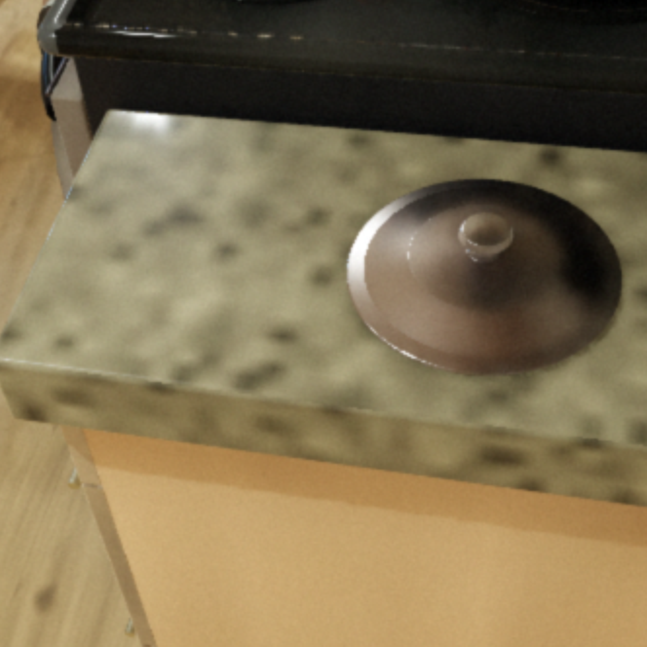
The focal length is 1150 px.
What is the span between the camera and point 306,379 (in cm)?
73.7

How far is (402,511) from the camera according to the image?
0.834 m

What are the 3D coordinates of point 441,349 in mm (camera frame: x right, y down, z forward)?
(75, 17, 742)

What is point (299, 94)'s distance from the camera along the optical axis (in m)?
0.898

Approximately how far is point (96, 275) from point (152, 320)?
2.46 inches

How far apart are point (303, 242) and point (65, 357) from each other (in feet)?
0.613

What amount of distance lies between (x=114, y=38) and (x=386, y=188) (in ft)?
0.792

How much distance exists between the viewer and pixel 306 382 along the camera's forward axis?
2.411ft

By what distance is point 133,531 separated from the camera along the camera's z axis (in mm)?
936

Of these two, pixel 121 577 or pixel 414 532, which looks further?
pixel 121 577

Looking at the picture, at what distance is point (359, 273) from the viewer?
0.791 meters

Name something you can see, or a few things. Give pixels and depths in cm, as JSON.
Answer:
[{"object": "metallic lid", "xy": [542, 254], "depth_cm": 77.8}]

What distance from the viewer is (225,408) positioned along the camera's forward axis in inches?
29.39

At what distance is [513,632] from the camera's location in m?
0.937

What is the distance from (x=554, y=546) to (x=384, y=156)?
314mm

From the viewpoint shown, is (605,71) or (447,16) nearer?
(605,71)

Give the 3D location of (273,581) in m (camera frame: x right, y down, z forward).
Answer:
(-0.042, 0.217, 0.954)
